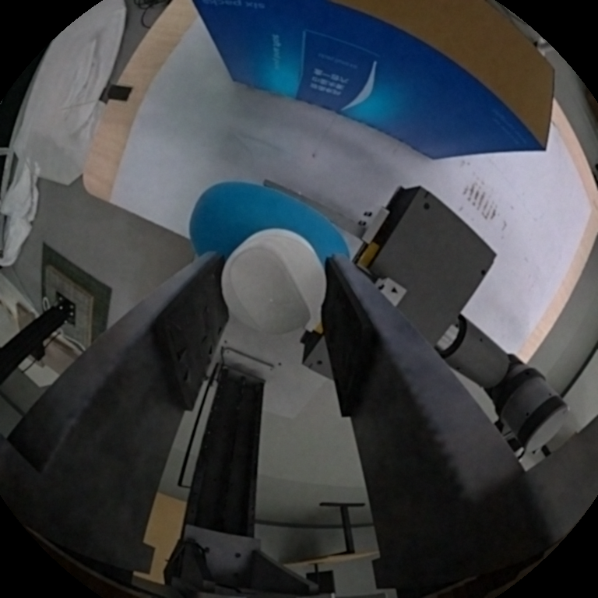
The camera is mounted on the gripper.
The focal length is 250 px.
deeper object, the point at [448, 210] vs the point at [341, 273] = point at [448, 210]
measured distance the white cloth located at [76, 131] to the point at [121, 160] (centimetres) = 101.0
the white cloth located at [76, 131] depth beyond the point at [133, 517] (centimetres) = 56.4
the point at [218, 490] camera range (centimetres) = 40.1
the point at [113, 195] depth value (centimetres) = 23.2
